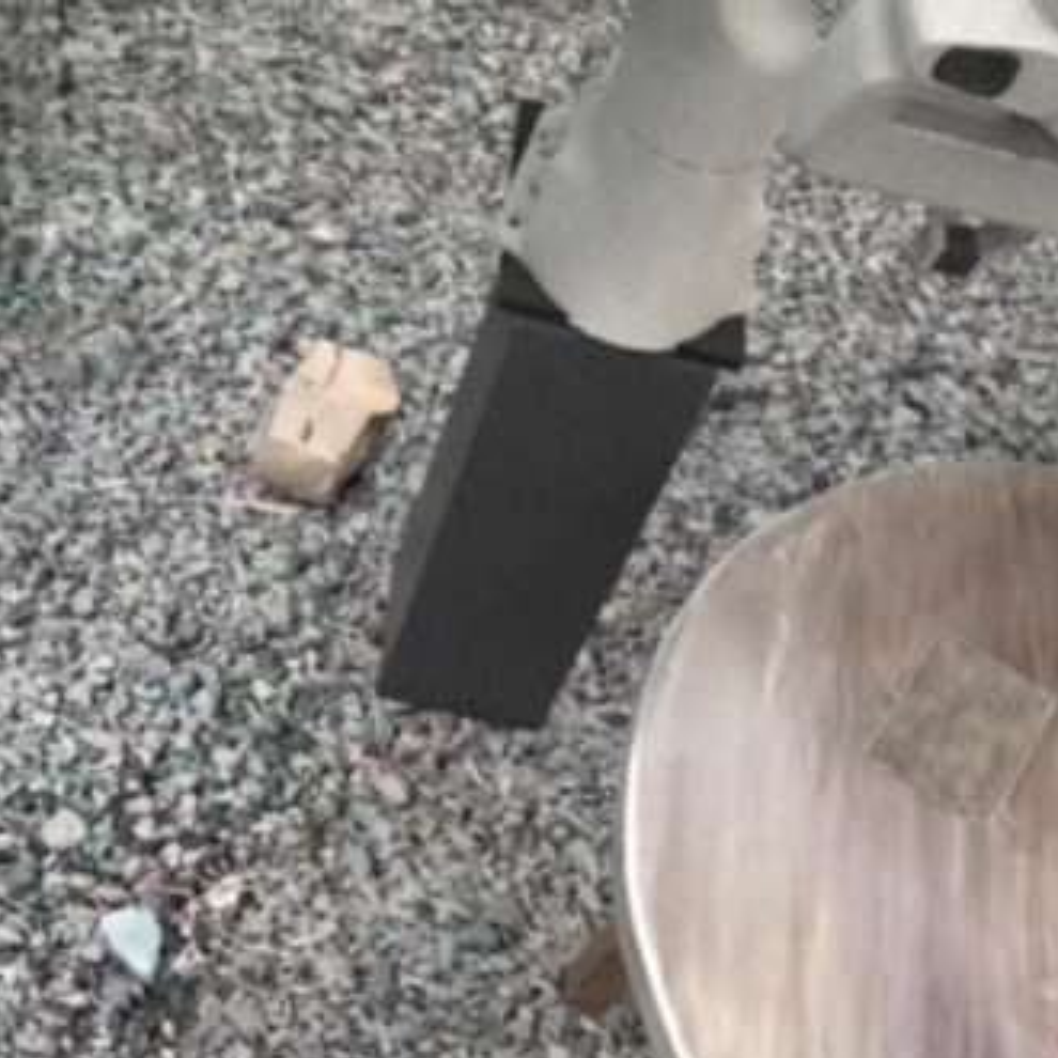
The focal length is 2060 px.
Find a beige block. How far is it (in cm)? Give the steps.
Pixel: (344, 386)
Edge pixels: (278, 391), (364, 448)
Size in pixels = √((364 - 278)² + (448 - 391)²) = 103 px
True size ≈ 8.9 cm
Distance from the camera = focal length × true size / size in pixels = 2060 × 8.9 / 103 = 178.0 cm
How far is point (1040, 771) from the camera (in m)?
1.128
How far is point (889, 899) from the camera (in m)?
1.051
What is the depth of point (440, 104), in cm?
215.5
